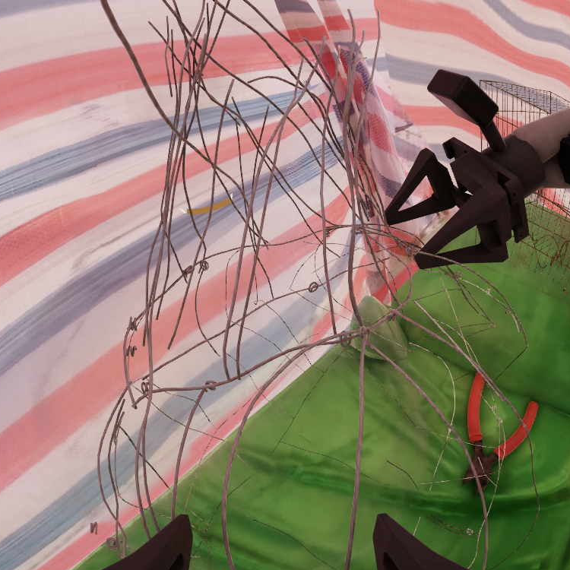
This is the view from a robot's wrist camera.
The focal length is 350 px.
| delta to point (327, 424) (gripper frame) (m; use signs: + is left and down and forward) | (-0.060, 0.139, 0.299) |
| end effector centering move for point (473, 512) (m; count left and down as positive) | (-0.216, 0.194) |
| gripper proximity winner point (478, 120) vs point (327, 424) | point (478, 120) |
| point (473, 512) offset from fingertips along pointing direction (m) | 0.161 |
